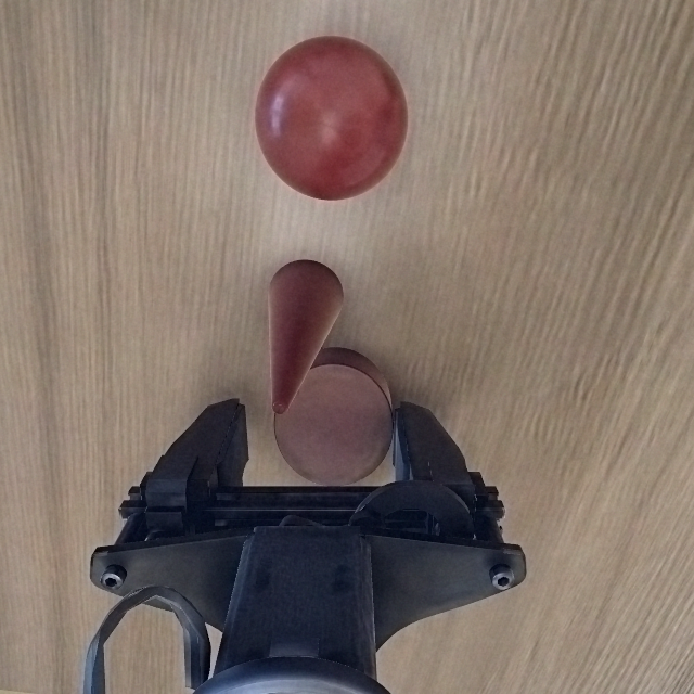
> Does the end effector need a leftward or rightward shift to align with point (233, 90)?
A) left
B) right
A
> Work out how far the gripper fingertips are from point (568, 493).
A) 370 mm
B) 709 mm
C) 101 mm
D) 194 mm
C
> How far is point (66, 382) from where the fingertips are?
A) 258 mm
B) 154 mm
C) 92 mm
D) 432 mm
C
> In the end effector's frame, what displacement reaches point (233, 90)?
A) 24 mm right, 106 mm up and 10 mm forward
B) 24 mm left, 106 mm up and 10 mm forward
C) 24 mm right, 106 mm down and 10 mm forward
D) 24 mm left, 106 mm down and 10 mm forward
B
